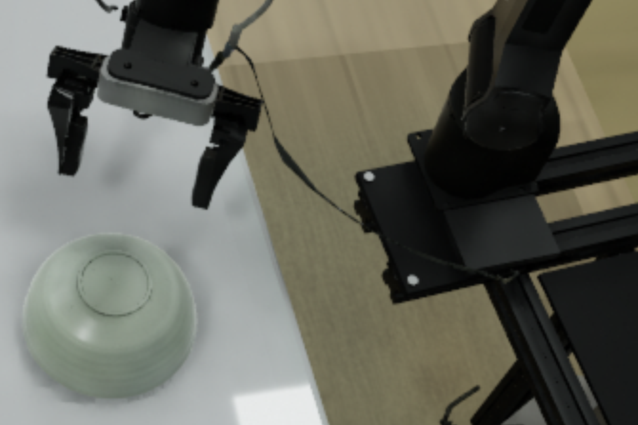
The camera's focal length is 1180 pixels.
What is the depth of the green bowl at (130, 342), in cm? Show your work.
Physical size ≈ 12.6 cm
Opposite edges: (23, 315), (195, 315)
Apparent size = 195 - 23 = 172 px
Depth = focal length · physical size / apparent size = 1180 · 12.6 / 172 = 86.4 cm
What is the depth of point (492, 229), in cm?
98.4
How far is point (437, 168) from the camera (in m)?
0.983
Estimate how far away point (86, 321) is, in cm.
83.3
